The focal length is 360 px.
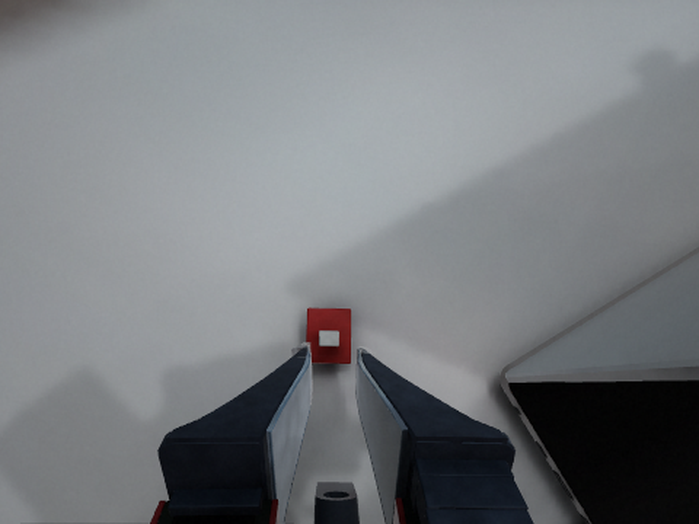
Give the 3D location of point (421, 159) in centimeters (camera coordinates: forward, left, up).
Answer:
(23.0, -4.5, 6.5)

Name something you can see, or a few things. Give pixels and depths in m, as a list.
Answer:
- red hook (322, 325): 0.192 m

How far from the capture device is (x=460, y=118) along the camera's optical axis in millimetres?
237

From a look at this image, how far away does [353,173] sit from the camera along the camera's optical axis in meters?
0.225

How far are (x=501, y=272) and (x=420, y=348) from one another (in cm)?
6.7

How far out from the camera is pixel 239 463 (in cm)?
9.3

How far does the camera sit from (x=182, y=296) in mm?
204

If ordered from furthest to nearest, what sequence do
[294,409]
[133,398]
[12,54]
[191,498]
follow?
[12,54] → [133,398] → [294,409] → [191,498]

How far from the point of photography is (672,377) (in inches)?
3.63

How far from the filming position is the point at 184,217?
212mm

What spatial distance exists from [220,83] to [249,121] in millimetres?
33

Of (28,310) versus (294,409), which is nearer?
(294,409)

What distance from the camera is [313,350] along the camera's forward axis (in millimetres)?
189

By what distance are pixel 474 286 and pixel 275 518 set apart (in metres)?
0.164

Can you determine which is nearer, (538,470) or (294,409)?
(294,409)

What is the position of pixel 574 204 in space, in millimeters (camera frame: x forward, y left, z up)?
(231, -139, 36)

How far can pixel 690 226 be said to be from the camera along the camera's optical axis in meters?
0.234

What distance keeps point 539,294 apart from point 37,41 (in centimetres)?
35.9
